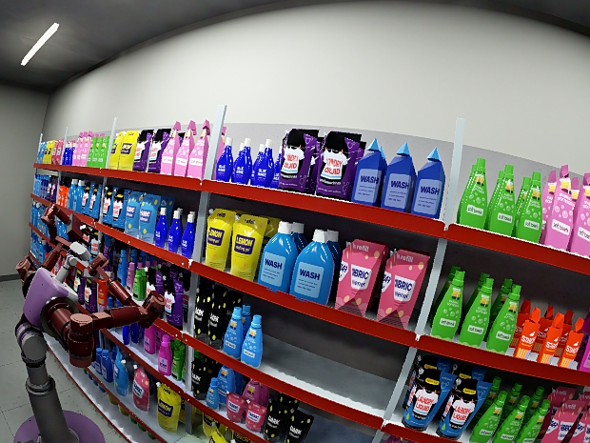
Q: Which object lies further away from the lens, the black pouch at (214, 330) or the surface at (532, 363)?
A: the black pouch at (214, 330)
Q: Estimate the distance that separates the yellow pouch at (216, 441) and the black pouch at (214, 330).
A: 59.3 cm
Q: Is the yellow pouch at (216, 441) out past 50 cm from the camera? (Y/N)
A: Y
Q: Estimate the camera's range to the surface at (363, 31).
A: 121.7 cm
